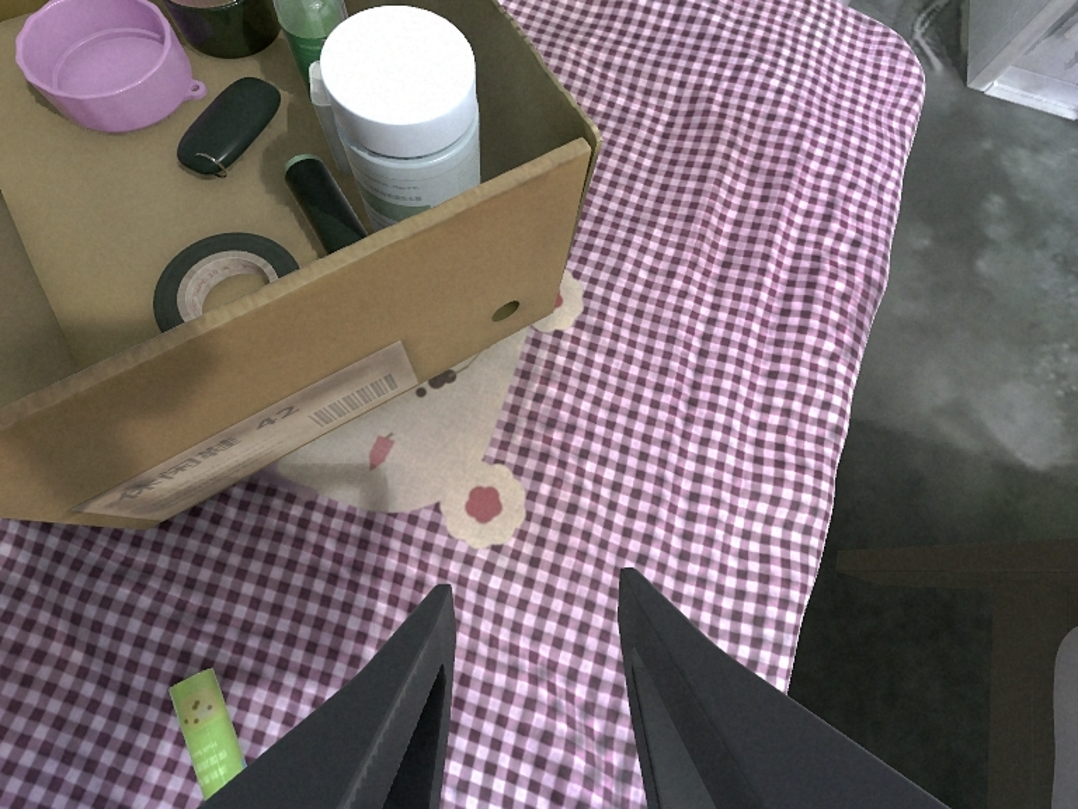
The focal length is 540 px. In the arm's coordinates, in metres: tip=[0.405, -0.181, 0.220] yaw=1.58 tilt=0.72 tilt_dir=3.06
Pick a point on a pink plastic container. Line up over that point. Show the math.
Pink plastic container: at (72, 58)
Going straight down, the gripper lands at: (514, 584)
Error right in the picture: about -0.224 m
Error up in the picture: about 0.267 m
Picture right, in the arm's axes = (cos(yaw), sin(yaw)) = (cos(1.58), sin(1.58)) = (-0.009, 1.000)
Picture up, in the arm's axes = (-sin(yaw), cos(yaw)) = (-1.000, -0.009)
Move = error right * picture right + error up * picture up = -0.224 * (-0.009, 1.000) + 0.267 * (-1.000, -0.009) = (-0.265, -0.226) m
New position = tip + move = (0.405, -0.181) + (-0.265, -0.226) = (0.140, -0.407) m
Length of the move = sqrt((-0.265)^2 + (-0.226)^2) = 0.348 m
Lined up to begin with (within 0.02 m)? 0.348 >= 0.02, so no
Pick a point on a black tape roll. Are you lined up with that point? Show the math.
Black tape roll: at (190, 295)
Going straight down, the gripper lands at: (514, 584)
Error right in the picture: about -0.141 m
Error up in the picture: about 0.127 m
Picture right, in the arm's axes = (cos(yaw), sin(yaw)) = (cos(1.58), sin(1.58)) = (-0.009, 1.000)
Picture up, in the arm's axes = (-sin(yaw), cos(yaw)) = (-1.000, -0.009)
Move = error right * picture right + error up * picture up = -0.141 * (-0.009, 1.000) + 0.127 * (-1.000, -0.009) = (-0.126, -0.142) m
New position = tip + move = (0.405, -0.181) + (-0.126, -0.142) = (0.279, -0.323) m
Length of the move = sqrt((-0.126)^2 + (-0.142)^2) = 0.190 m
Lined up (within 0.02 m)? 0.190 >= 0.02, so no
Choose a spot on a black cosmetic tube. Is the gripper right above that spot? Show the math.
Black cosmetic tube: at (303, 177)
Going straight down, the gripper lands at: (514, 584)
Error right in the picture: about -0.094 m
Error up in the picture: about 0.183 m
Picture right, in the arm's axes = (cos(yaw), sin(yaw)) = (cos(1.58), sin(1.58)) = (-0.009, 1.000)
Picture up, in the arm's axes = (-sin(yaw), cos(yaw)) = (-1.000, -0.009)
Move = error right * picture right + error up * picture up = -0.094 * (-0.009, 1.000) + 0.183 * (-1.000, -0.009) = (-0.182, -0.096) m
New position = tip + move = (0.405, -0.181) + (-0.182, -0.096) = (0.223, -0.277) m
Length of the move = sqrt((-0.182)^2 + (-0.096)^2) = 0.206 m
Lined up (within 0.02 m)? 0.206 >= 0.02, so no
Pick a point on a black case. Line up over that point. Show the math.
Black case: at (221, 125)
Going straight down, the gripper lands at: (514, 584)
Error right in the picture: about -0.139 m
Error up in the picture: about 0.217 m
Picture right, in the arm's axes = (cos(yaw), sin(yaw)) = (cos(1.58), sin(1.58)) = (-0.009, 1.000)
Picture up, in the arm's axes = (-sin(yaw), cos(yaw)) = (-1.000, -0.009)
Move = error right * picture right + error up * picture up = -0.139 * (-0.009, 1.000) + 0.217 * (-1.000, -0.009) = (-0.216, -0.141) m
New position = tip + move = (0.405, -0.181) + (-0.216, -0.141) = (0.189, -0.322) m
Length of the move = sqrt((-0.216)^2 + (-0.141)^2) = 0.258 m
Lined up to begin with (within 0.02 m)? 0.258 >= 0.02, so no
